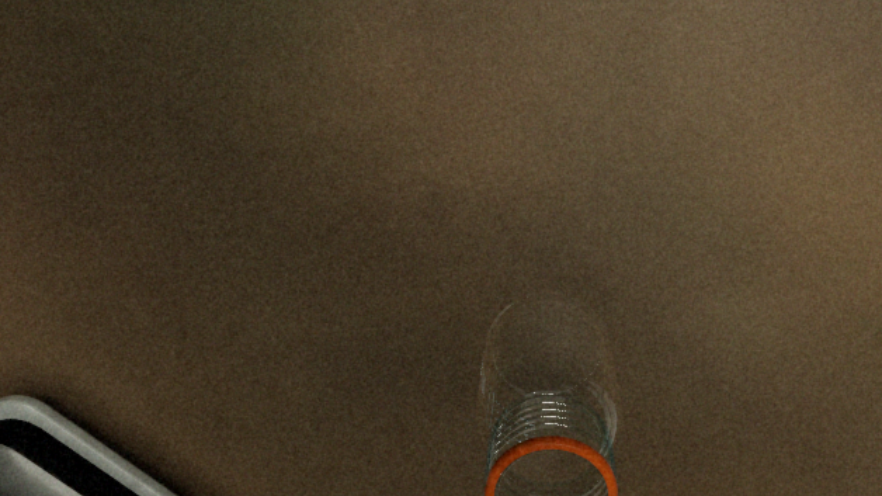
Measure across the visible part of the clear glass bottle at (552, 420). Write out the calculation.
Actual size: about 5.2 cm
Edges: (477, 420), (620, 420)
Size in pixels = 620 - 477 = 143 px
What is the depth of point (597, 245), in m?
0.293
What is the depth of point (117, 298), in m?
0.302
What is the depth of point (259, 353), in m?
0.310
